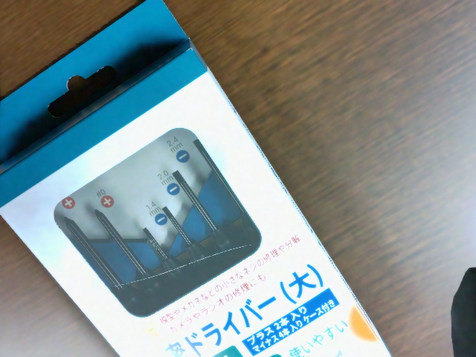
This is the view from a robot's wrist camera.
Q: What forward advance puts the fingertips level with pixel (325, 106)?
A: Roughly 0.078 m
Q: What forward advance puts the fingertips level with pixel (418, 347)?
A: Roughly 0.054 m
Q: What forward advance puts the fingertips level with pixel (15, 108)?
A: Roughly 0.073 m
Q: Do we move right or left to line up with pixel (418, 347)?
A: Right
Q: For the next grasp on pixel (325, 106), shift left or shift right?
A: Right
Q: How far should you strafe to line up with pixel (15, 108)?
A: Left: 0.064 m
